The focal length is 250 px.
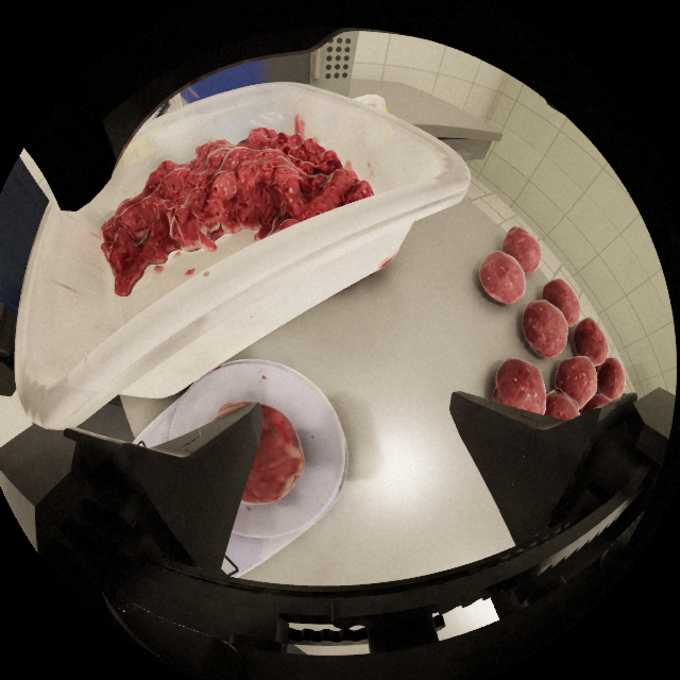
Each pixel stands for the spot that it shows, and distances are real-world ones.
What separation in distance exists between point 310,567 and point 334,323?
237 mm

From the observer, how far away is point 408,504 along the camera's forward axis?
0.191 metres

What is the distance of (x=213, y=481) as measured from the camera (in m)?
0.061

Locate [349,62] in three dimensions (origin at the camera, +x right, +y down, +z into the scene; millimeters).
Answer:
(24, -742, 387)

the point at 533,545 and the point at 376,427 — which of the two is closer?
the point at 533,545

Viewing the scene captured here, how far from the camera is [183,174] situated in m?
0.242

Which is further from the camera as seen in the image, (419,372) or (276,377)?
(419,372)

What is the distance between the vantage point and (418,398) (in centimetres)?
22.9

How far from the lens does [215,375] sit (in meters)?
0.183

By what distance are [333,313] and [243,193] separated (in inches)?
7.18

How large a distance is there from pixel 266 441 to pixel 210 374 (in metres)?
0.085

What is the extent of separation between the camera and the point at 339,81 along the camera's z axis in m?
0.438

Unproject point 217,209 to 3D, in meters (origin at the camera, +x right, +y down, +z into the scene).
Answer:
(-0.143, -0.152, 0.247)

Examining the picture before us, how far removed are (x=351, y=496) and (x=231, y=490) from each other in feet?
0.510

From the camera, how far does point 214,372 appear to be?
0.184 m

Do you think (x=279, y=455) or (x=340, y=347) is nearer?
(x=279, y=455)

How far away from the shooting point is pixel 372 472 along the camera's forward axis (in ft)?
0.660
